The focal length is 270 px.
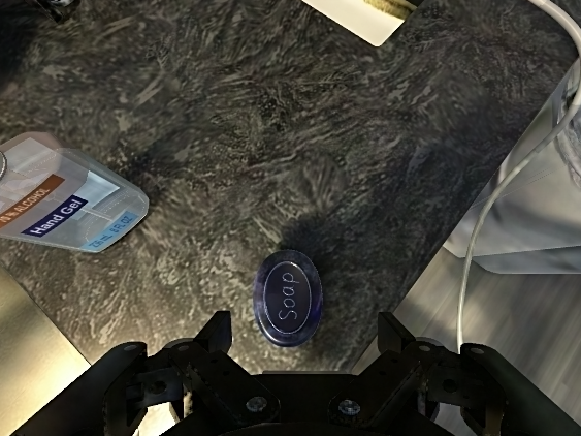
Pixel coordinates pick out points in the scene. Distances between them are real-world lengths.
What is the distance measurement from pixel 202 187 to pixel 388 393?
23.9cm

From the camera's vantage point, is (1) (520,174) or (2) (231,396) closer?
(2) (231,396)

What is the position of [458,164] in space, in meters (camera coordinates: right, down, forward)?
(0.166, -0.053, 0.261)

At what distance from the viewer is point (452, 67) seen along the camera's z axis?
291 millimetres

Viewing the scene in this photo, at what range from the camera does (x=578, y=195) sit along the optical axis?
47.0 centimetres

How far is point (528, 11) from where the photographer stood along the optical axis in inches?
12.02

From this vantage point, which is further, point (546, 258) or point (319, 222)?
point (546, 258)

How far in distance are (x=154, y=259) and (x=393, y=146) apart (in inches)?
9.97

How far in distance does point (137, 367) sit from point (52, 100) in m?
0.34

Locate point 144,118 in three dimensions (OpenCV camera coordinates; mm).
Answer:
(-152, -105, 292)

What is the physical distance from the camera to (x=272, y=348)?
8.97 inches

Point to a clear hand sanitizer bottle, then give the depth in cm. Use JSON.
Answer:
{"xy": [71, 206], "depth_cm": 19.1}

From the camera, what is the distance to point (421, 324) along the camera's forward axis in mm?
994

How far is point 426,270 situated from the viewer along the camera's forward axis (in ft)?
3.42

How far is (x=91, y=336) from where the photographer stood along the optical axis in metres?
0.24

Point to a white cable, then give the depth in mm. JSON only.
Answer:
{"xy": [579, 41], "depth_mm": 273}

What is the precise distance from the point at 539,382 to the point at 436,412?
4.169 feet

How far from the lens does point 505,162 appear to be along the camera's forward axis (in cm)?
63.4
